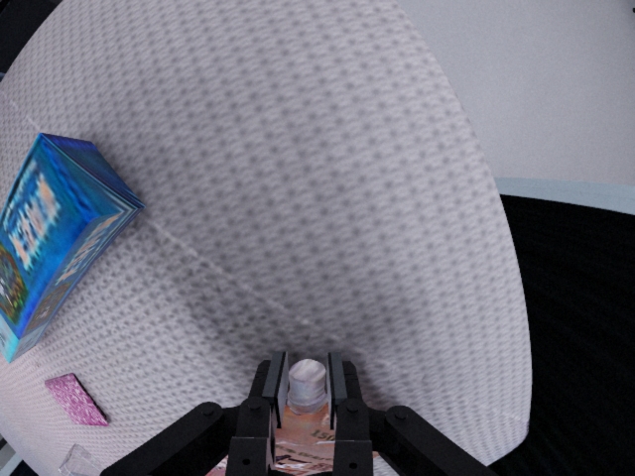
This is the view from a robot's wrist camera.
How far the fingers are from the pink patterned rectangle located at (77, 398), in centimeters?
24.7 cm.
